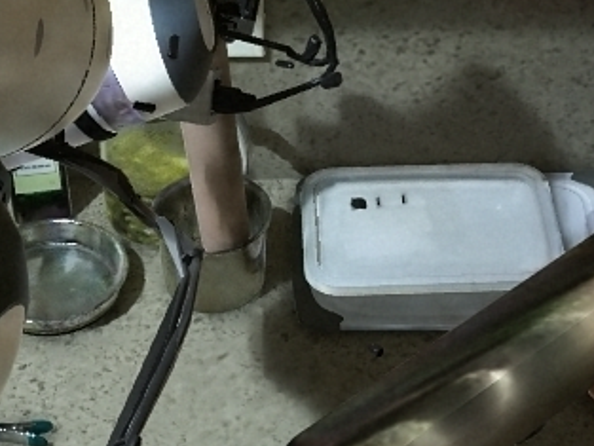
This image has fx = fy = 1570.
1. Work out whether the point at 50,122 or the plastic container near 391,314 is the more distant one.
plastic container near 391,314
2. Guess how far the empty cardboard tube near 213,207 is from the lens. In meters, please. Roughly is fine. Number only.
1.3
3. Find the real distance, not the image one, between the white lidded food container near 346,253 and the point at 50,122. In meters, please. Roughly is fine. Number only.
0.8
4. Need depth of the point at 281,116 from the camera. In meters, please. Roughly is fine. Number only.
1.4
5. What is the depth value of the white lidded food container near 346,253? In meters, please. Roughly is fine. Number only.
1.4
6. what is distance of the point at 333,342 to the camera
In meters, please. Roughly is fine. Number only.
1.3
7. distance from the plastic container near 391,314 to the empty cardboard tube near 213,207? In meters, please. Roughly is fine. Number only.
0.2
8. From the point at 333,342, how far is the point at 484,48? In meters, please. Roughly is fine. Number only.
0.3
